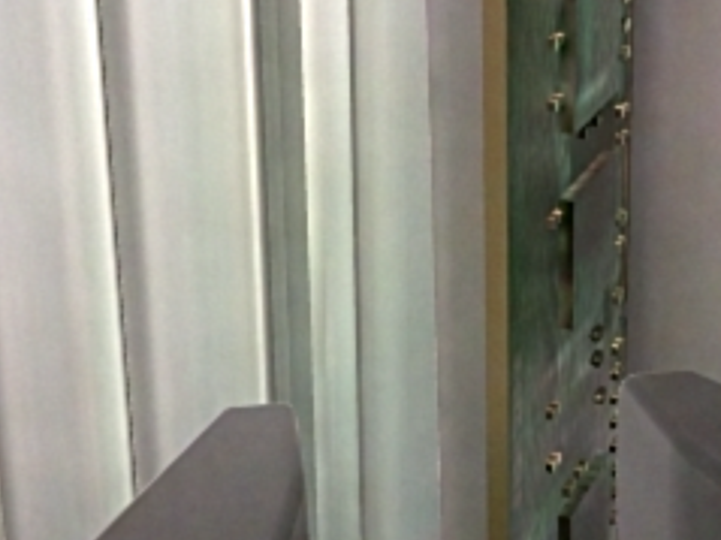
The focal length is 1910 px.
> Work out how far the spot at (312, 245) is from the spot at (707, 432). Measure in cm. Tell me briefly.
Close to 9.0 cm.
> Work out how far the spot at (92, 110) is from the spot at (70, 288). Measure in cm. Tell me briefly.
Close to 1.8 cm.
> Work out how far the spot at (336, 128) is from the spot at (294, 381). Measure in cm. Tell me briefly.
Close to 2.6 cm.
